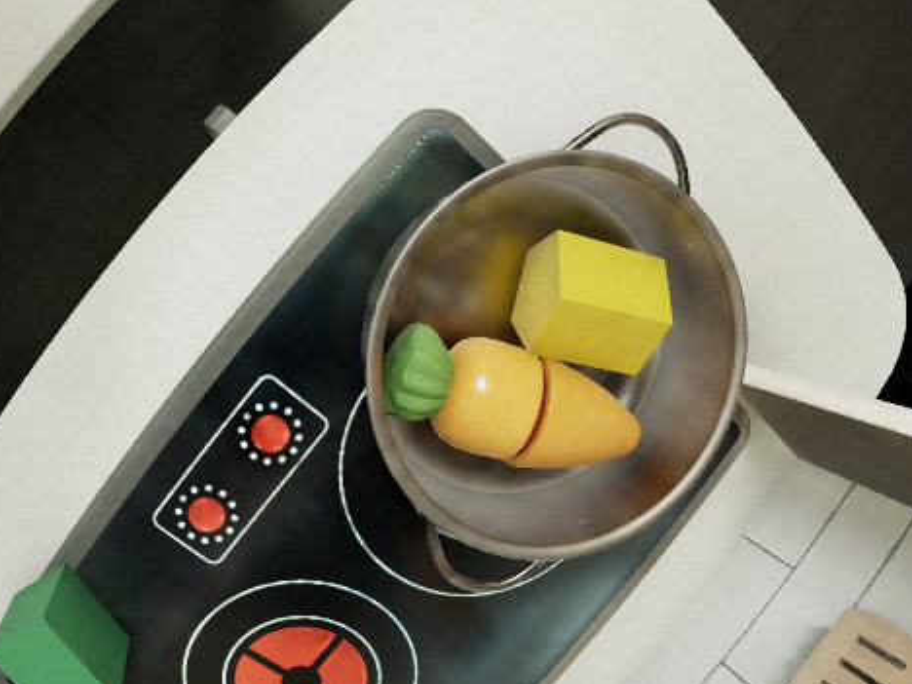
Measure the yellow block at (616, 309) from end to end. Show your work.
Actual size ≈ 5.4 cm
Endpoints: (518, 285), (671, 323)
Apparent size = sqrt((671 - 518)^2 + (323 - 285)^2) = 158 px
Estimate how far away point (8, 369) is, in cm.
64.3
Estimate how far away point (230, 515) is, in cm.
22.5
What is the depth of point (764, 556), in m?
0.296
